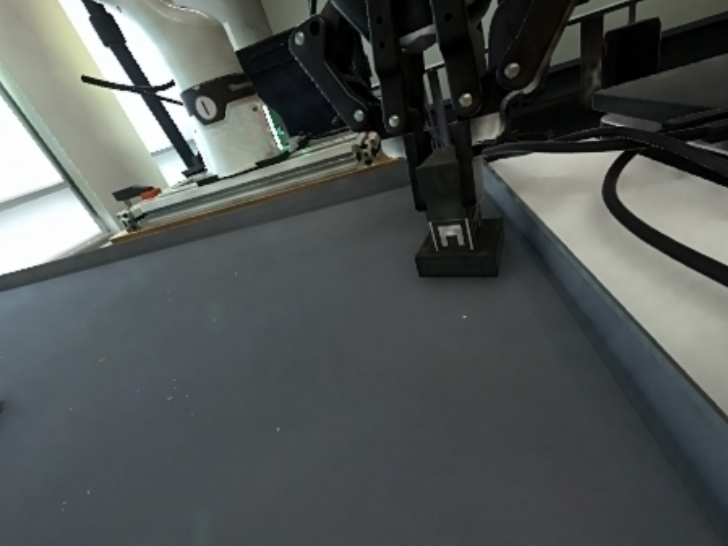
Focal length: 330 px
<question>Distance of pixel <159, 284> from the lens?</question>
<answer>12.2 inches.</answer>
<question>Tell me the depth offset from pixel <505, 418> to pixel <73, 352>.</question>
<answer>5.4 inches.</answer>
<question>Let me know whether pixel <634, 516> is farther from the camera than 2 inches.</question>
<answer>Yes.</answer>
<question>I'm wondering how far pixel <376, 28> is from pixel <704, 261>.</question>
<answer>6.0 inches.</answer>
